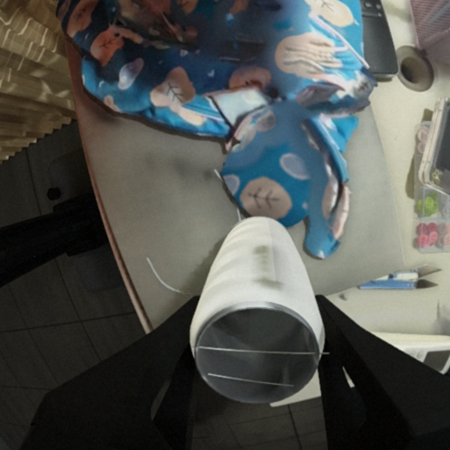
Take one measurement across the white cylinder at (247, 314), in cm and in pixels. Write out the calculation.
Physical span ≈ 4.4 cm
Endpoints: (189, 332), (314, 294)
Span in pixels = √((314 − 189)² + (332 − 294)²) = 131 px
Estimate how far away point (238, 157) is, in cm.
21.5
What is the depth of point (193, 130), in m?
0.212
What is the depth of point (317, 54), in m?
0.190
